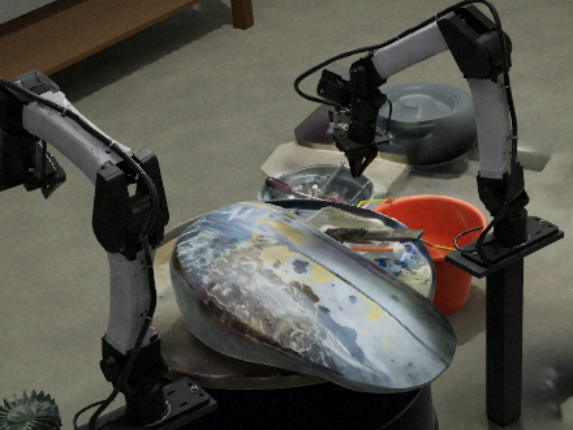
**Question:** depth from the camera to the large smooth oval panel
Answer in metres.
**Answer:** 1.90 metres

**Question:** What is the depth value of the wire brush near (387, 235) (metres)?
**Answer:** 2.19 metres

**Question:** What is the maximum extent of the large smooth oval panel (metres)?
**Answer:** 0.50 metres

